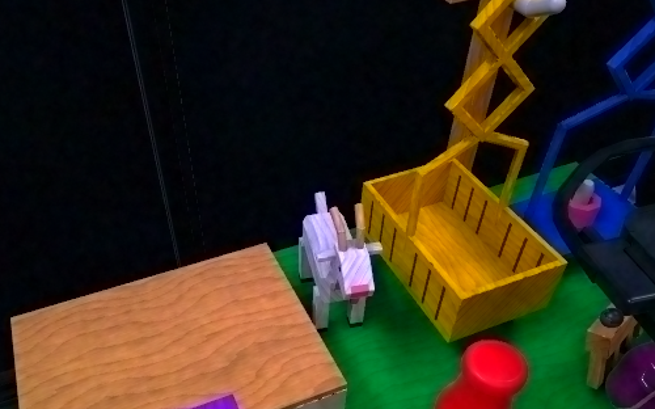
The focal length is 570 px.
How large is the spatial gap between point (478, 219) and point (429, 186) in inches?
1.35

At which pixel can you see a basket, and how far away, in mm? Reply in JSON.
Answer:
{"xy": [464, 256], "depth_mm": 316}

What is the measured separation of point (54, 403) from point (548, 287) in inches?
8.98

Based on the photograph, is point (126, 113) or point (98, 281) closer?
point (126, 113)

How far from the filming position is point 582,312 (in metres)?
0.316

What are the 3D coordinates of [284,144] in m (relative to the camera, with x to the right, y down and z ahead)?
(-0.033, -0.041, 0.422)

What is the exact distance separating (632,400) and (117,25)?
0.317m

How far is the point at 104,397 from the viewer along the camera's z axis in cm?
21.0

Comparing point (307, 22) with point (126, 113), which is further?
point (307, 22)

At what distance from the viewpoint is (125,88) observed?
0.342 meters

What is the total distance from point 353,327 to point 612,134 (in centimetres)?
41.9

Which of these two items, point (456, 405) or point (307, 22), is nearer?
point (456, 405)

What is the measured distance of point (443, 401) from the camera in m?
0.217

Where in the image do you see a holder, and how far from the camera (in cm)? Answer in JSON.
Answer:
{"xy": [542, 222], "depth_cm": 33.7}

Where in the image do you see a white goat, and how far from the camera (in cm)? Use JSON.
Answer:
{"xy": [321, 239], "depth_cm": 28.6}

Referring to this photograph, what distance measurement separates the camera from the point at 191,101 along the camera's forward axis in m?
0.367

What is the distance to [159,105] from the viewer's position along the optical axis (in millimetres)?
332

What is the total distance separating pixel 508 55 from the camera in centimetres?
24.0

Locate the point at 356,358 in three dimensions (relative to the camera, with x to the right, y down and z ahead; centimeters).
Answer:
(1.4, 7.9, 28.5)

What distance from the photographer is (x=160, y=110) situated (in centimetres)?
33.4
